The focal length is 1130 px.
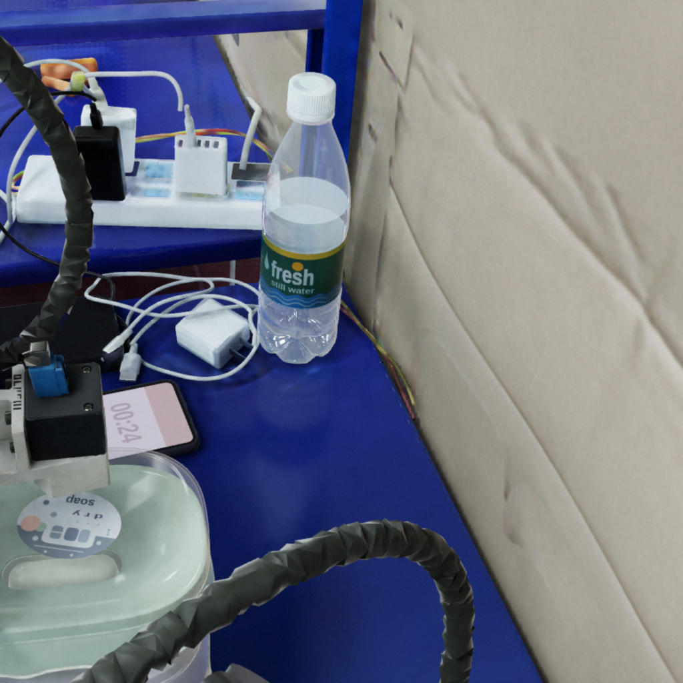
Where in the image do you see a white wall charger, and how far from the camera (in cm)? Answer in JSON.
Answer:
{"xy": [233, 333], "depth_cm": 86.6}

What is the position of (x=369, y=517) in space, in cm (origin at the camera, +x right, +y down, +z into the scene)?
(1.9, 12.0, 77.1)

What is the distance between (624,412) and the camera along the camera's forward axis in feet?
1.873

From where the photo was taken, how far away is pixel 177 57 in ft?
4.046

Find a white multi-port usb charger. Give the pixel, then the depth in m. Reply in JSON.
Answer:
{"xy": [200, 168], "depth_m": 0.970}

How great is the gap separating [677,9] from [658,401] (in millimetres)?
181

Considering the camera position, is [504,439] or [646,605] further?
[504,439]

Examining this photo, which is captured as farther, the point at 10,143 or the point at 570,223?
the point at 10,143

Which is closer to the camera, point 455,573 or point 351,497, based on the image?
point 455,573

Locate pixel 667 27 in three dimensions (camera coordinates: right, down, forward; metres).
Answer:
(0.142, -0.136, 0.492)

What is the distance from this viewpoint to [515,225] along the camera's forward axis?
0.644m

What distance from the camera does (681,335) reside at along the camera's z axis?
20.57 inches

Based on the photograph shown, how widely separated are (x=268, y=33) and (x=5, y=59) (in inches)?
28.53

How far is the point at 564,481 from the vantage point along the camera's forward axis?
638mm

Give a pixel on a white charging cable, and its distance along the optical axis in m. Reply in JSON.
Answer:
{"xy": [127, 371], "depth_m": 0.849}

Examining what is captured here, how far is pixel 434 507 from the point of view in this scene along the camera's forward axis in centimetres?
78.3

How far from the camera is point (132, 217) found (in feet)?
3.246

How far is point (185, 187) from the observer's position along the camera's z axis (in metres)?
0.983

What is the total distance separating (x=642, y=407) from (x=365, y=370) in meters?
0.350

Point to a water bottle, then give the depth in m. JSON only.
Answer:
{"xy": [303, 333], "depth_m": 0.851}

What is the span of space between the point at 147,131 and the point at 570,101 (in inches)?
24.46
